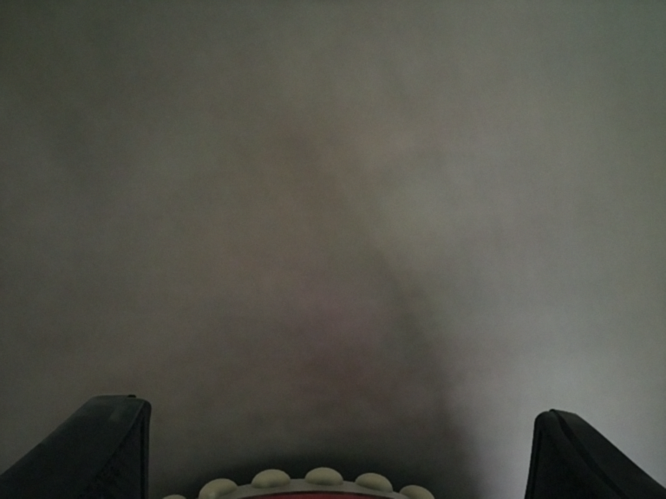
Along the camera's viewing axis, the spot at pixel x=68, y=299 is 156 millimetres out.
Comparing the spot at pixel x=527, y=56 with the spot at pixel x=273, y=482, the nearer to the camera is the spot at pixel x=527, y=56.
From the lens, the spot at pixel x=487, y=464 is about 195 millimetres away.
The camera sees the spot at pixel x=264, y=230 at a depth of 153 millimetres.
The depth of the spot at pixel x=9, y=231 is 147 millimetres.
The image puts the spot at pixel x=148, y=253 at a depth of 152 millimetres.
